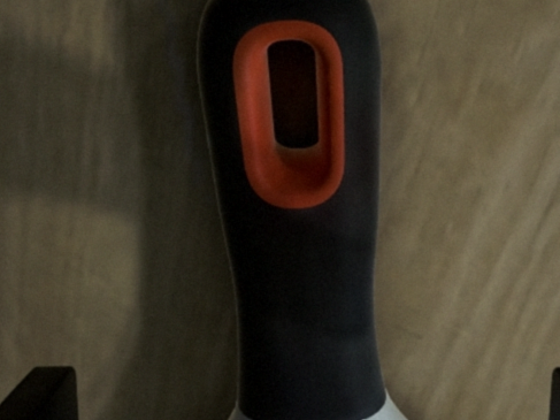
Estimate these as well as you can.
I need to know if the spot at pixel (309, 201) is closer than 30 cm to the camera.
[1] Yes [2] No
1
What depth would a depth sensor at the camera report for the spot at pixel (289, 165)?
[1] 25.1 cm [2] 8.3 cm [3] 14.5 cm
3
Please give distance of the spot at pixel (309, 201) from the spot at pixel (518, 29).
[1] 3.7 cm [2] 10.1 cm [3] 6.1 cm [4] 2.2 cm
3
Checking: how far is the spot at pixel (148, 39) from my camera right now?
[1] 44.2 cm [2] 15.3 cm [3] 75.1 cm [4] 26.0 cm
2
